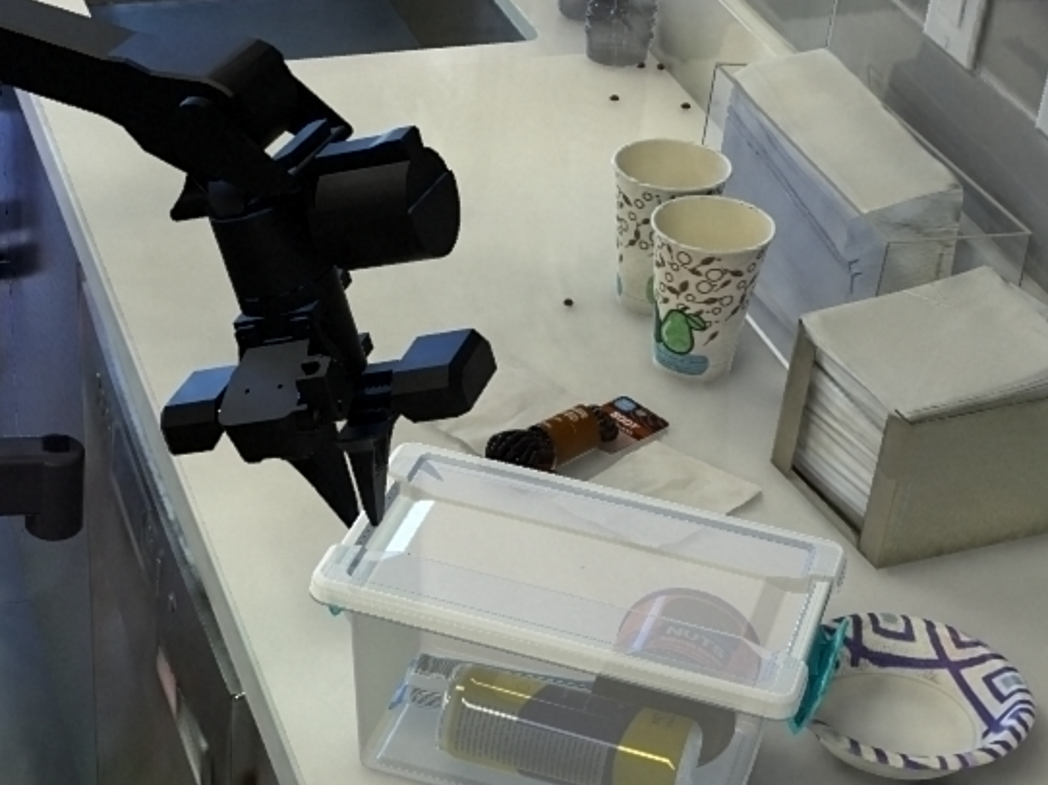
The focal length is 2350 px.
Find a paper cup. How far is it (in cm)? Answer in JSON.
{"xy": [727, 244], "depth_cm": 173.1}
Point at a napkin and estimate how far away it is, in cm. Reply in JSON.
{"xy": [975, 312], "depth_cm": 156.2}
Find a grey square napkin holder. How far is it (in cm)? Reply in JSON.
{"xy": [940, 505], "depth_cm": 153.2}
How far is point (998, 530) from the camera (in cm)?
156.5
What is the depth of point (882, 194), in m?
1.642
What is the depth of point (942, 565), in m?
1.554
